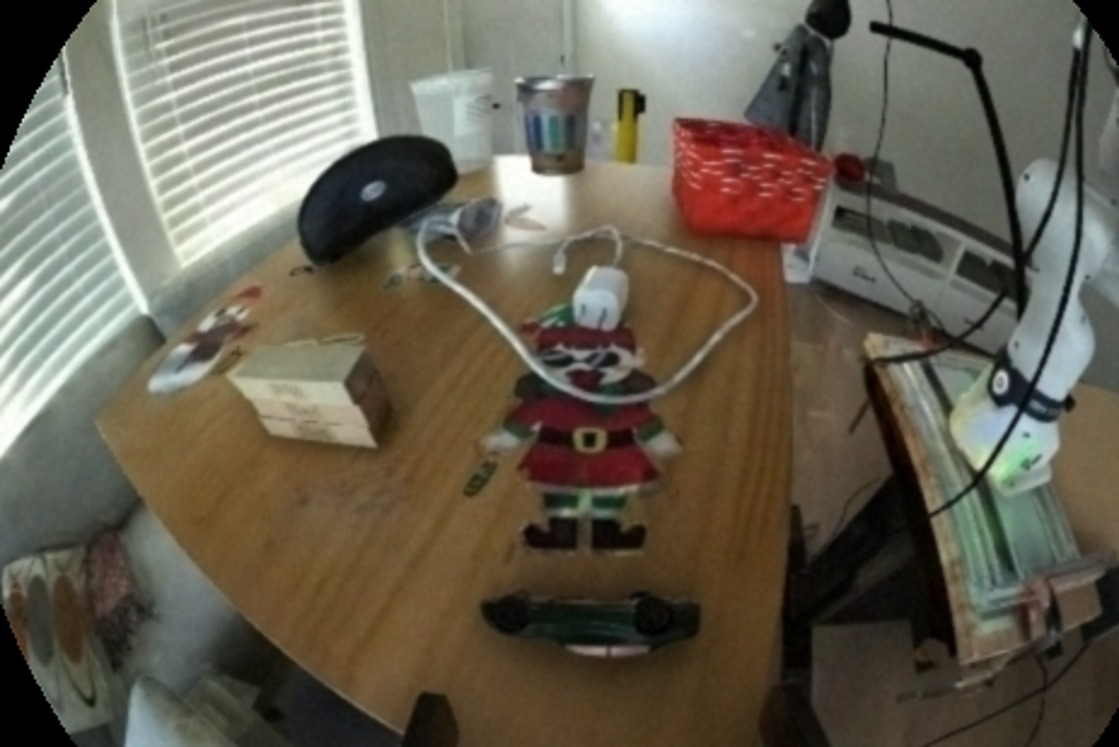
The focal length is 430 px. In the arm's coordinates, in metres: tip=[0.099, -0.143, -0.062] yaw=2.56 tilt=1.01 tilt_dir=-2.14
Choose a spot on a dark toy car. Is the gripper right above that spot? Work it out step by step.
Dark toy car: pixel (615, 632)
Where the gripper would land: (607, 693)
Error right in the image: about 0.002 m
Error up in the image: about 0.017 m
Image right, in the arm's axes = (cos(yaw), sin(yaw)) = (cos(2.56), sin(2.56)) = (-0.836, 0.549)
Image up, in the arm's axes = (-sin(yaw), cos(yaw)) = (-0.549, -0.836)
Move = error right * image right + error up * image up = 0.002 * (-0.836, 0.549) + 0.017 * (-0.549, -0.836) = (-0.011, -0.013) m
Target = tip + move = (0.099, -0.143) + (-0.011, -0.013) = (0.088, -0.156) m
Distance to move = sqrt((-0.011)^2 + (-0.013)^2) = 0.017 m
Lined up (within 0.02 m)? 0.017 < 0.02, so yes
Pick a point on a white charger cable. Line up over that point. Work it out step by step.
White charger cable: pixel (559, 267)
Where the gripper would land: (607, 693)
Error right in the image: about -0.025 m
Error up in the image: about 0.248 m
Image right, in the arm's axes = (cos(yaw), sin(yaw)) = (cos(2.56), sin(2.56)) = (-0.836, 0.549)
Image up, in the arm's axes = (-sin(yaw), cos(yaw)) = (-0.549, -0.836)
Move = error right * image right + error up * image up = -0.025 * (-0.836, 0.549) + 0.248 * (-0.549, -0.836) = (-0.115, -0.221) m
Target = tip + move = (0.099, -0.143) + (-0.115, -0.221) = (-0.016, -0.364) m
Distance to move = sqrt((-0.115)^2 + (-0.221)^2) = 0.249 m
Lined up to begin with (within 0.02 m)? 0.249 >= 0.02, so no
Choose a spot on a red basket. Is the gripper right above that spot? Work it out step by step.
Red basket: pixel (738, 204)
Where the gripper would land: (607, 693)
Error right in the image: about 0.120 m
Error up in the image: about 0.327 m
Image right, in the arm's axes = (cos(yaw), sin(yaw)) = (cos(2.56), sin(2.56)) = (-0.836, 0.549)
Image up, in the arm's axes = (-sin(yaw), cos(yaw)) = (-0.549, -0.836)
Move = error right * image right + error up * image up = 0.120 * (-0.836, 0.549) + 0.327 * (-0.549, -0.836) = (-0.280, -0.207) m
Target = tip + move = (0.099, -0.143) + (-0.280, -0.207) = (-0.181, -0.350) m
Distance to move = sqrt((-0.280)^2 + (-0.207)^2) = 0.348 m
Lined up (within 0.02 m)? 0.348 >= 0.02, so no
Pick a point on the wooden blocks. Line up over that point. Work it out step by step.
Wooden blocks: pixel (349, 417)
Where the gripper would land: (607, 693)
Error right in the image: about -0.116 m
Error up in the image: about 0.103 m
Image right, in the arm's axes = (cos(yaw), sin(yaw)) = (cos(2.56), sin(2.56)) = (-0.836, 0.549)
Image up, in the arm's axes = (-sin(yaw), cos(yaw)) = (-0.549, -0.836)
Move = error right * image right + error up * image up = -0.116 * (-0.836, 0.549) + 0.103 * (-0.549, -0.836) = (0.040, -0.150) m
Target = tip + move = (0.099, -0.143) + (0.040, -0.150) = (0.139, -0.293) m
Distance to move = sqrt(0.040^2 + (-0.150)^2) = 0.155 m
Lined up to begin with (within 0.02 m)? 0.155 >= 0.02, so no
